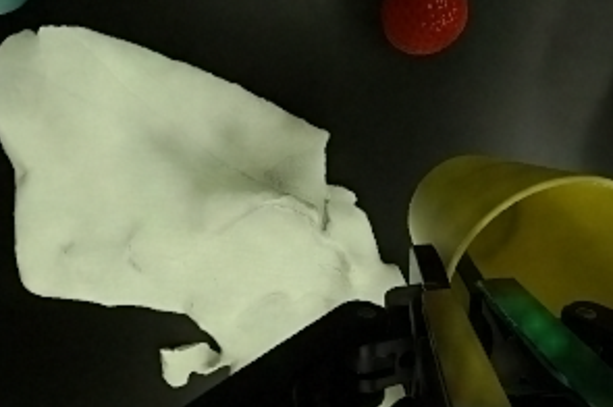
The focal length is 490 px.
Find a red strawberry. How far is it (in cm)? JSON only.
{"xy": [414, 3], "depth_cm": 25.1}
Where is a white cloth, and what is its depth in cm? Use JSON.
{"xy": [242, 233], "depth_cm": 30.5}
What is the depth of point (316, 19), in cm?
28.9
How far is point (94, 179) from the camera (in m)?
0.284
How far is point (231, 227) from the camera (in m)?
0.300
